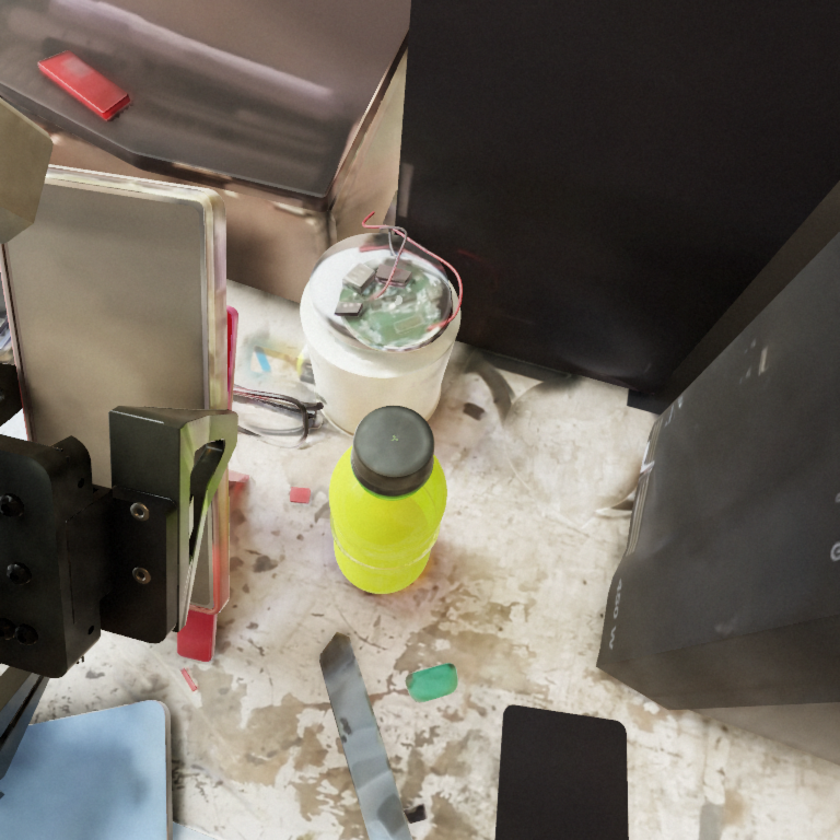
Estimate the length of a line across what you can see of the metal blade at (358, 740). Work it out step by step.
Real span ~ 2.1 cm
Endpoints: (342, 745), (380, 734)
Span in pixels = sqrt((380 - 342)**2 + (745 - 734)**2) = 40 px
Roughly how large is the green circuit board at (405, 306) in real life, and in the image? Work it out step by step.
Real span ~ 6.2 cm
Endpoints: (339, 290), (449, 318)
Span in pixels = sqrt((449 - 339)**2 + (318 - 290)**2) = 114 px
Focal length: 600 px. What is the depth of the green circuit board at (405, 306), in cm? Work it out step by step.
Distance = focal length * real span / span in pixels = 600 * 6.2 / 114 = 32.6 cm
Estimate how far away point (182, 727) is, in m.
0.329
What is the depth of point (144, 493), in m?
0.162
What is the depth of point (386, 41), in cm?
42.3
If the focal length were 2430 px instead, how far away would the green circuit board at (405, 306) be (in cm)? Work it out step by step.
Distance = focal length * real span / span in pixels = 2430 * 6.2 / 114 = 132.2 cm
